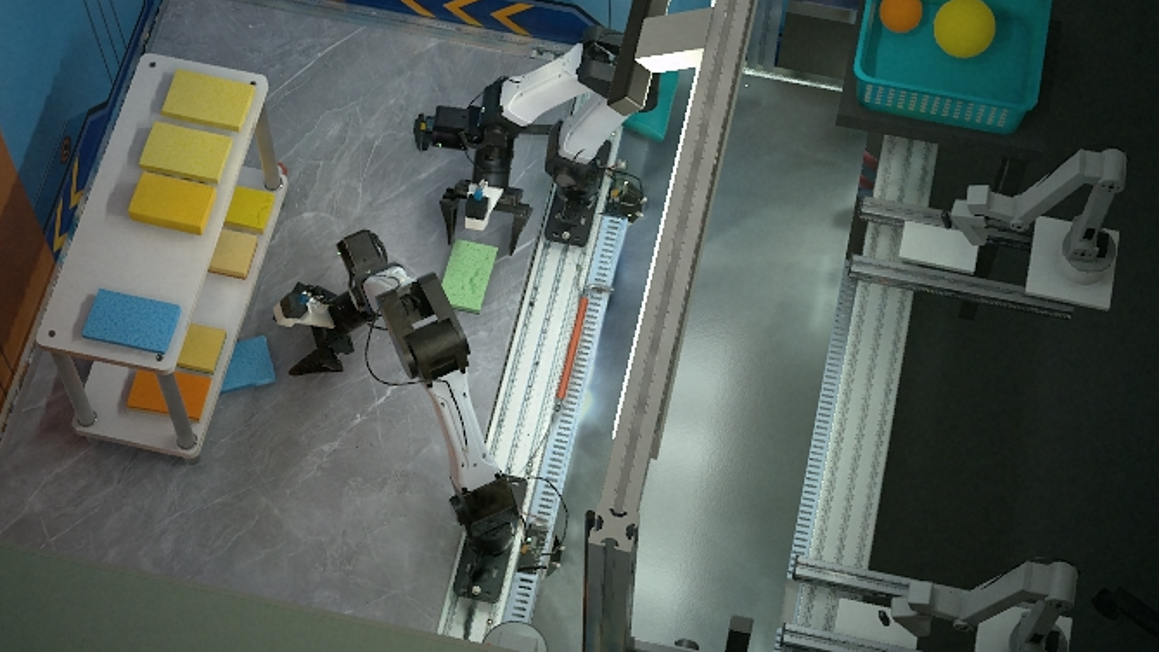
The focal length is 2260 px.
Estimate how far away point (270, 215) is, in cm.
355.3
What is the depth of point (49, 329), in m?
3.14
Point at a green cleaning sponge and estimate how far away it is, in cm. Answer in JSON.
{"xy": [478, 265], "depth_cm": 356.3}
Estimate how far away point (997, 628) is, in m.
3.24
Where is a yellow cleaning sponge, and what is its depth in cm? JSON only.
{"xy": [147, 199], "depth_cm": 321.1}
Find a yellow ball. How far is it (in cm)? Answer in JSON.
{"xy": [966, 28], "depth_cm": 362.9}
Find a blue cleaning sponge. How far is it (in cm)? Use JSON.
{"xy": [149, 326], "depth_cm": 313.2}
